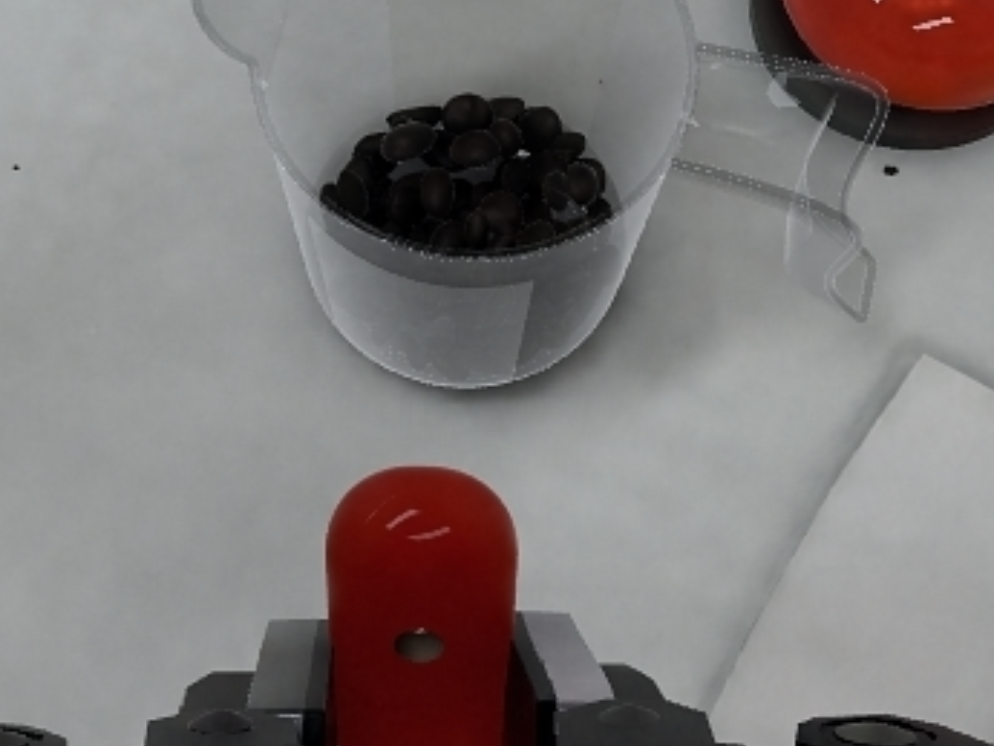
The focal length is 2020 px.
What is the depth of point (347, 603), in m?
0.184
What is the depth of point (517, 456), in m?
0.426
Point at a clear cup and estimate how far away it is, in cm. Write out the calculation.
Position in the image: (473, 1)
Edges: (276, 160), (838, 67)
Span in pixels = sqrt((838 - 276)**2 + (160 - 67)**2) = 570 px
Physical span ~ 11.5 cm
Depth = focal length * physical span / span in pixels = 2020 * 11.5 / 570 = 40.8 cm
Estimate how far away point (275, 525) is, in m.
0.422
